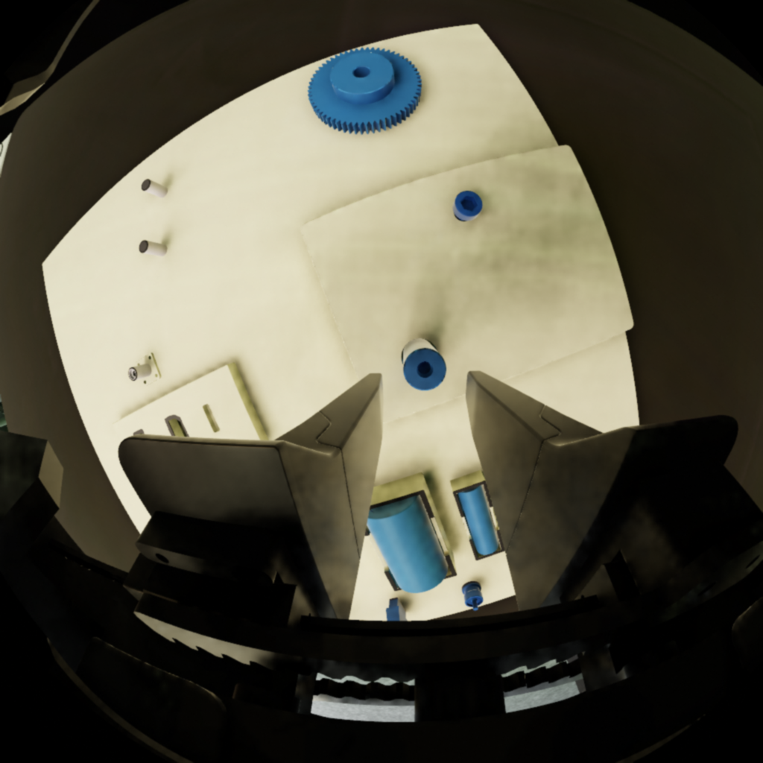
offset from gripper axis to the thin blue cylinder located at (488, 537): right 4.7 centimeters, then down 10.8 centimeters
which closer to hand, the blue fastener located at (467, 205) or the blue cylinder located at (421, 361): the blue cylinder
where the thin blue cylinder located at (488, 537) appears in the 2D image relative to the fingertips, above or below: below
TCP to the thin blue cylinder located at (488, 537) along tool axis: 1.8 centimeters
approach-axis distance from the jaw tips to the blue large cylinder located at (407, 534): 0.7 centimeters
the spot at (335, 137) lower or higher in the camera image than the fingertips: higher
